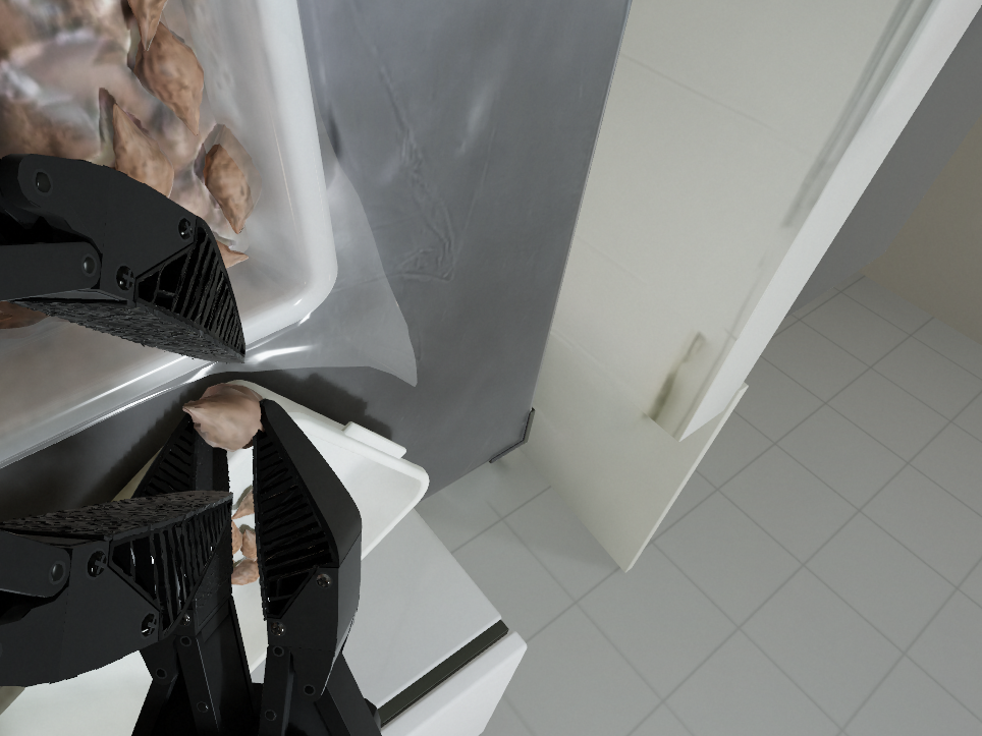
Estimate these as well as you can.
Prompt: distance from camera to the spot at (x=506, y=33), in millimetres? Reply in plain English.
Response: Estimated at 433 mm.

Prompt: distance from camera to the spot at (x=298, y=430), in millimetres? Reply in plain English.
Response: Estimated at 213 mm.

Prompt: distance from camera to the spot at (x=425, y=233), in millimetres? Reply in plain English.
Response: Estimated at 509 mm.

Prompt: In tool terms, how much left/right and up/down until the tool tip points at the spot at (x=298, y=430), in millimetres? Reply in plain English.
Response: I'd say 15 mm to the right and 1 mm down.

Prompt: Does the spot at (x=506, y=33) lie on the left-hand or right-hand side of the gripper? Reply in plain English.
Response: Should be right.

